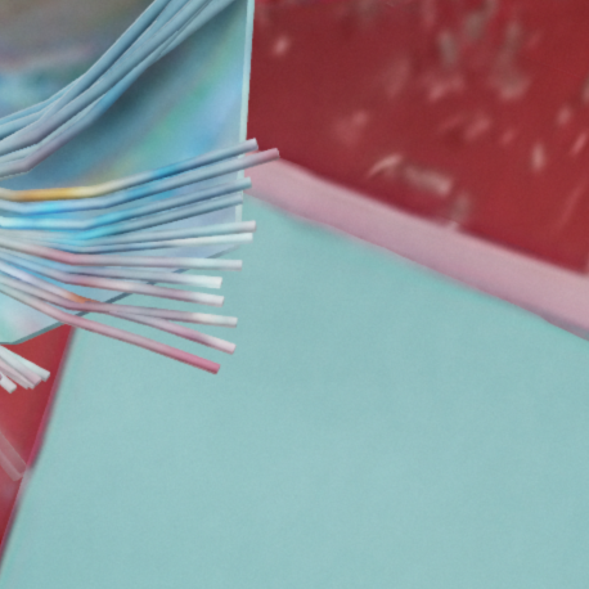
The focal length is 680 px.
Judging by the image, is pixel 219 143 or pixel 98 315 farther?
pixel 98 315

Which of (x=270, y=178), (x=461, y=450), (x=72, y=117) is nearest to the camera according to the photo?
(x=72, y=117)

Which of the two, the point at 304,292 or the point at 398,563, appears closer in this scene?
the point at 304,292

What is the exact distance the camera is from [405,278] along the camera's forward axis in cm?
21.6

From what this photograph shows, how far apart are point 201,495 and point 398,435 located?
74 mm

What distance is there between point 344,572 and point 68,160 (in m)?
0.20

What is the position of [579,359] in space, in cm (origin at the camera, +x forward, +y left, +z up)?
(22.2, -9.2, -2.1)

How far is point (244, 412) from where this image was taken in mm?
232

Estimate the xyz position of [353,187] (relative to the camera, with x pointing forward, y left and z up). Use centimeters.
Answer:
(21.2, -1.8, 3.2)

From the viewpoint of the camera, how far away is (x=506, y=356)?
8.76 inches

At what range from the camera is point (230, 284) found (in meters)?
0.22

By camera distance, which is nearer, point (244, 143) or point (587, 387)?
point (244, 143)

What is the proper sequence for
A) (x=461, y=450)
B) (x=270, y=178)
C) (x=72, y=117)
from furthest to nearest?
(x=461, y=450) → (x=270, y=178) → (x=72, y=117)

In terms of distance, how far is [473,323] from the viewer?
22.0 centimetres

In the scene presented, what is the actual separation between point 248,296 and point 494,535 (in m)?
0.12

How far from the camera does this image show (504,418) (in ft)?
0.75

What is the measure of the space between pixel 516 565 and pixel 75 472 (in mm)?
165

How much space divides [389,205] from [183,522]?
0.14m

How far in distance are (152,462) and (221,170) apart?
0.17 meters

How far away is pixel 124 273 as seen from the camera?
103mm

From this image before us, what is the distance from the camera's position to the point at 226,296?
0.722 ft

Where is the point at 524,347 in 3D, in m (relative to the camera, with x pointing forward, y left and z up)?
(0.221, -0.074, -0.018)

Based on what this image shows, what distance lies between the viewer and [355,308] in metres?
0.22
